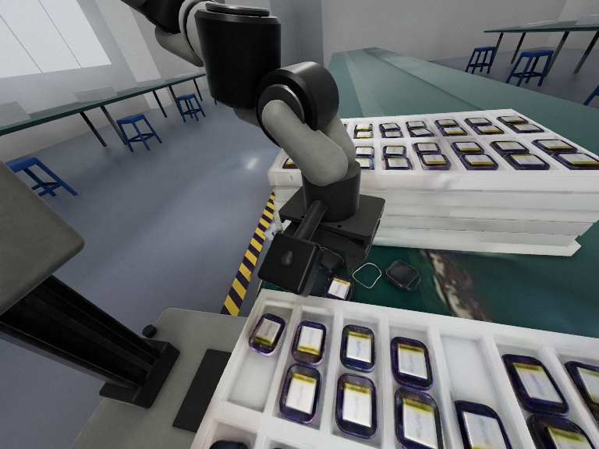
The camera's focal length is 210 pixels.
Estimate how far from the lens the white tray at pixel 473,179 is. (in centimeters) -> Roughly 28.3 cm from the viewpoint.
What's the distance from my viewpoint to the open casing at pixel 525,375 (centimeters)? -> Depth: 20.6 cm.
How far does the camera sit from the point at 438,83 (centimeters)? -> About 131.2 cm.
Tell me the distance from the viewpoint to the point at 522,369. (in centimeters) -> Its depth is about 21.0 cm.
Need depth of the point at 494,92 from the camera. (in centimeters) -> The camera is 102.9 cm from the point at 494,92.
